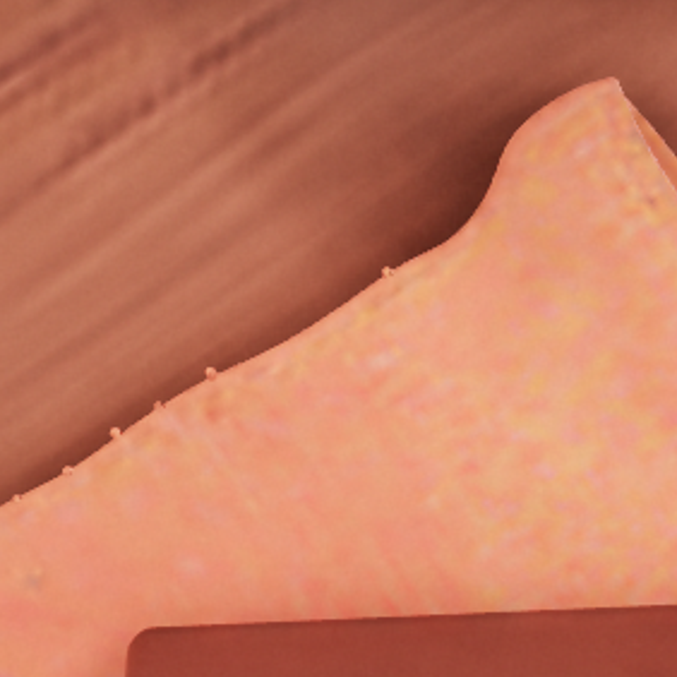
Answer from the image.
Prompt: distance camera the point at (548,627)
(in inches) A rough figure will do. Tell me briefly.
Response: It's roughly 3 in from the lens.

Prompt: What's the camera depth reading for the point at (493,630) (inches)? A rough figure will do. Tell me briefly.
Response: Maybe 3 in.

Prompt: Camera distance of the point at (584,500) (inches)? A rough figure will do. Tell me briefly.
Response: Around 3 in.

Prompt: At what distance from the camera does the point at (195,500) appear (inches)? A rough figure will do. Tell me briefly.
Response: That's 4 in.

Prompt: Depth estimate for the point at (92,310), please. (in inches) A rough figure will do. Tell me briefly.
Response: Close to 4 in.

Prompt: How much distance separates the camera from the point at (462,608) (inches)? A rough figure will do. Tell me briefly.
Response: Looks like 4 in.

